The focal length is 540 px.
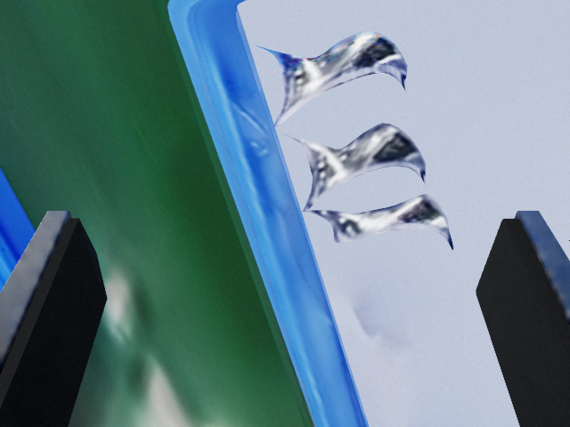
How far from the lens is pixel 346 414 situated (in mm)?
525

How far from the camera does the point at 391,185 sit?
42.8 centimetres

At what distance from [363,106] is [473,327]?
0.209 metres

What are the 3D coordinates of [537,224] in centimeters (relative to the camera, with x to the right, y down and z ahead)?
(4.7, 0.2, 10.0)

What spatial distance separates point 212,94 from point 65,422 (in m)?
0.324

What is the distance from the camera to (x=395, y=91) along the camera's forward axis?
0.394 metres

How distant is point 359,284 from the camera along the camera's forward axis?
1.583ft

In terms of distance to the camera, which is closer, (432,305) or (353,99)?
(353,99)

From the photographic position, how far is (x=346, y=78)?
0.385 metres

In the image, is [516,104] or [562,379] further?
[516,104]

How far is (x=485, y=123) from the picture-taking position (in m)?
0.378

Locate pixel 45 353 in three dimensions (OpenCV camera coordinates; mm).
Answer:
(-39, 23, 87)

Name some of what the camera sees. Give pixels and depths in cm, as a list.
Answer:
- blue tray (198, 34): 38.6 cm

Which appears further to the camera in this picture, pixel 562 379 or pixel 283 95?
pixel 283 95

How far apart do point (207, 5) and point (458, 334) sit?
33.5 centimetres

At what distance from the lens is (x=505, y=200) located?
397 millimetres

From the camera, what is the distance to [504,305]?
10.2 cm

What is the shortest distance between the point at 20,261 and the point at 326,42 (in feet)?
1.124
